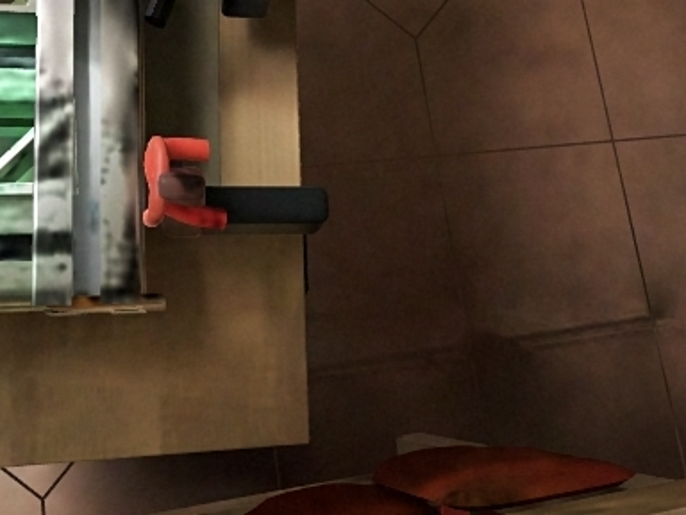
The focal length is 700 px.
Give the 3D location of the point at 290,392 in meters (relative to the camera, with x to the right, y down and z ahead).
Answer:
(-0.024, 0.061, 0.318)

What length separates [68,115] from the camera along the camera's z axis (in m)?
0.271

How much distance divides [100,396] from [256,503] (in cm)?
50.8

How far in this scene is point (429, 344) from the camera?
1231 mm

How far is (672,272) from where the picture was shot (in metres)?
1.354

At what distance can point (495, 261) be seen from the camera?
1286mm

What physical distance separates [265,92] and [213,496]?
915mm

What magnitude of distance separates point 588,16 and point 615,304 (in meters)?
0.579

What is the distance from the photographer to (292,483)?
3.742 feet

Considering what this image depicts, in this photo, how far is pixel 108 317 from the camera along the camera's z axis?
0.306 m

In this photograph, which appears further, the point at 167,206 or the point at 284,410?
the point at 284,410

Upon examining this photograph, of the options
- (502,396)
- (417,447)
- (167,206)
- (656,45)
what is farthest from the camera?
(656,45)

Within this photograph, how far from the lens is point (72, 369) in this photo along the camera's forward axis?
299mm

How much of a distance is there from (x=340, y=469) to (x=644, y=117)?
899 mm

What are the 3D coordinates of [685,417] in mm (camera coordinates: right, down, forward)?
(622, 291, 1302)

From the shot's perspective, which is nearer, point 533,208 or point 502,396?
point 502,396

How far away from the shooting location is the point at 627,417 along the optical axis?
4.198 feet

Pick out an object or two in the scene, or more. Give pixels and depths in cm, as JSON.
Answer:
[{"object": "red padded cloth", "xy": [504, 480], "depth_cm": 44.3}]
